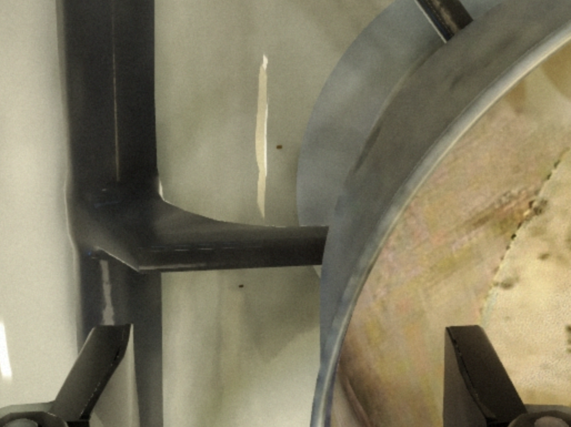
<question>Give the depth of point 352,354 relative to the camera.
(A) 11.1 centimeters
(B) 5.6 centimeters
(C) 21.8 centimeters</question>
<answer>(C) 21.8 centimeters</answer>
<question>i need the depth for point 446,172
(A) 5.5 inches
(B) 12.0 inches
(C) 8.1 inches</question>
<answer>(C) 8.1 inches</answer>
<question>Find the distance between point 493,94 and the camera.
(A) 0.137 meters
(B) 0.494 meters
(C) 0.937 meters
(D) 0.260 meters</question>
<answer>(A) 0.137 meters</answer>
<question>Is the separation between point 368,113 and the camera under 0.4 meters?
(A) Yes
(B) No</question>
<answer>(A) Yes</answer>
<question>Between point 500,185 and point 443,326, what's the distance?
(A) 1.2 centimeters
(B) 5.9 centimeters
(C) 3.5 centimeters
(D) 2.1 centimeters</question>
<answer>(C) 3.5 centimeters</answer>
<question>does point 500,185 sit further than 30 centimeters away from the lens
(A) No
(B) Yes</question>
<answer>(A) No</answer>
